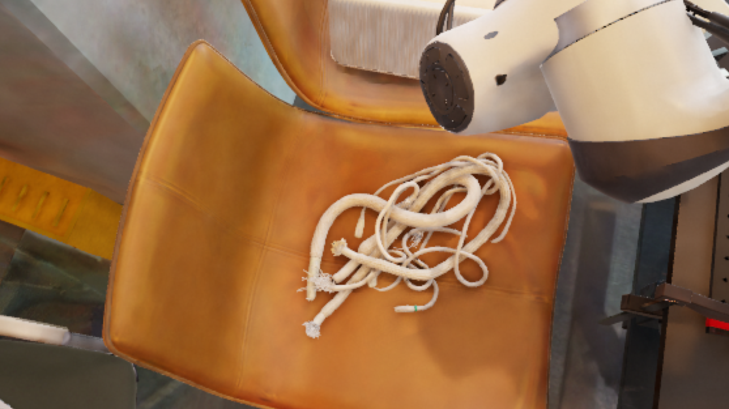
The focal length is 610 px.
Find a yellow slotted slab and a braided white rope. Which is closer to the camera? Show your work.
Yellow slotted slab: pixel (96, 217), depth ≈ 147.4 cm
Braided white rope: pixel (412, 273), depth ≈ 82.4 cm
Compare the depths: 82.4 < 147.4
Closer to the camera: braided white rope
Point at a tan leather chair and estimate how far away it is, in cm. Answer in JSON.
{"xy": [255, 165], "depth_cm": 83.3}
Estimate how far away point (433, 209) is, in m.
0.867
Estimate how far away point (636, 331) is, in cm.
128.7
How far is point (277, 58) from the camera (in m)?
0.813
